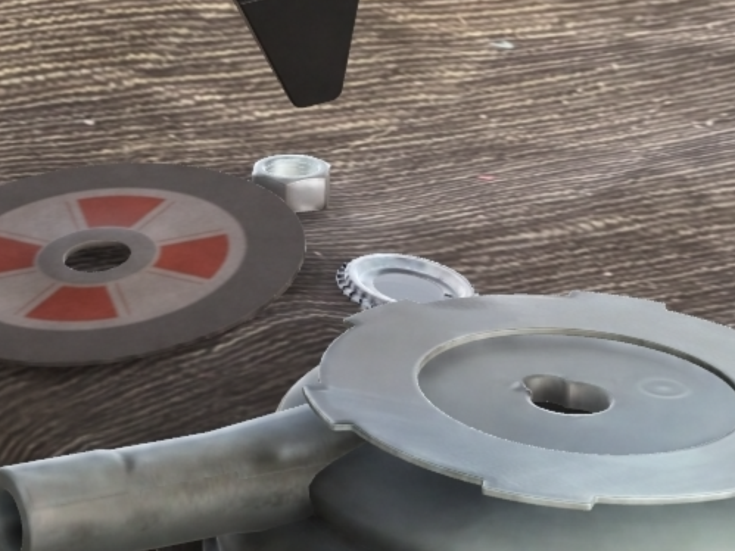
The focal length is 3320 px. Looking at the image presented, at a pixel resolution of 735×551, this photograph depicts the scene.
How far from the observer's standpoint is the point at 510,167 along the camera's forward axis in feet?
2.870

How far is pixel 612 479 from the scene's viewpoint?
59.7 cm

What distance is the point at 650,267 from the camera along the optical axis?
32.25 inches

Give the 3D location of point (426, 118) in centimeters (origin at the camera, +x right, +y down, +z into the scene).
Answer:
(1.6, -4.2, 89.9)

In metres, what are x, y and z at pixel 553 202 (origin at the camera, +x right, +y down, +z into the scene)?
(0.047, -0.018, 0.842)

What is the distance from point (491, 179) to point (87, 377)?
0.166 m

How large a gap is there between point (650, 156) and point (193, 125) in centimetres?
12.1

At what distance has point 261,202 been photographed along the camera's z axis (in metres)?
0.797

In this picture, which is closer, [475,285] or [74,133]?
[475,285]

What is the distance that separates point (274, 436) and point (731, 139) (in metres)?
0.311

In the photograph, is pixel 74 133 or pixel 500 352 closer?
pixel 500 352

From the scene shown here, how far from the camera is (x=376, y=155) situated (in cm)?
87.6

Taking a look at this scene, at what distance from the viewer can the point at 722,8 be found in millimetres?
982

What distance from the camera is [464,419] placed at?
2.057ft

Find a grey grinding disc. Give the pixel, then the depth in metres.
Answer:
[208, 285], 0.763 metres

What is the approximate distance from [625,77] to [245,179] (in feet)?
0.448

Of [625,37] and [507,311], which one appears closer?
[507,311]

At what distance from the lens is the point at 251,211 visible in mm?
794
